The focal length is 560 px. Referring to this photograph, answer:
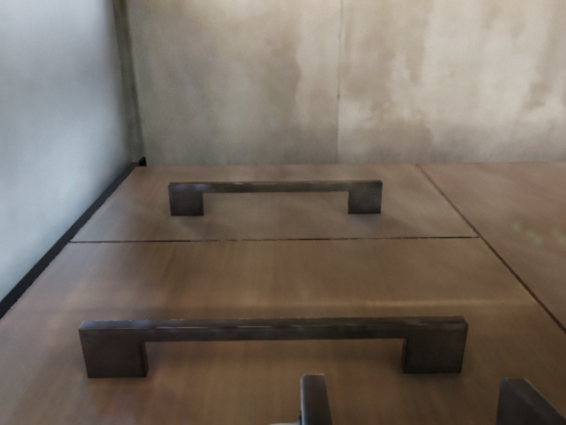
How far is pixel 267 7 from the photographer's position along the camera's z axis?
820mm

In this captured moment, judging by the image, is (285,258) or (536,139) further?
(536,139)

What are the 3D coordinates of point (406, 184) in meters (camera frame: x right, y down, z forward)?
(0.151, -0.031, 0.693)

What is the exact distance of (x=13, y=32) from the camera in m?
0.471

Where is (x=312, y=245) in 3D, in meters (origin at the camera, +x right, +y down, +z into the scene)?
(0.027, 0.032, 0.511)

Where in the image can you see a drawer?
(422,216)

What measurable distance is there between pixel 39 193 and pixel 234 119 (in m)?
0.414

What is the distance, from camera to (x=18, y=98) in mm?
471

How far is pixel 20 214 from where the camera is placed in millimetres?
462

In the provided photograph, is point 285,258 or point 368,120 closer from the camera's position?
point 285,258

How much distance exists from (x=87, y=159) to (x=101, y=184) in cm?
5.3

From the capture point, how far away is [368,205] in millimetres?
589

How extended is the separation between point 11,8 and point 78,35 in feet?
0.514

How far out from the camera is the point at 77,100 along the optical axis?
0.610 meters

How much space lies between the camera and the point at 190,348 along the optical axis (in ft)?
1.143

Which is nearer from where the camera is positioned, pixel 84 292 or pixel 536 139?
pixel 84 292

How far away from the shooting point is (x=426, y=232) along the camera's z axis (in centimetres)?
54.0

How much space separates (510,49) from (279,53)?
0.332 m
